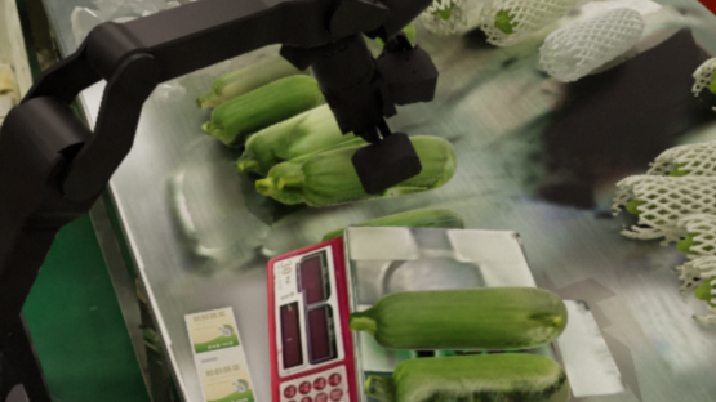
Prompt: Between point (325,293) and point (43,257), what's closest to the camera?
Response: Point (43,257)

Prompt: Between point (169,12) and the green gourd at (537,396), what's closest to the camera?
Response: Point (169,12)

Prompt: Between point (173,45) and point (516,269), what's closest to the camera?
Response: Point (173,45)

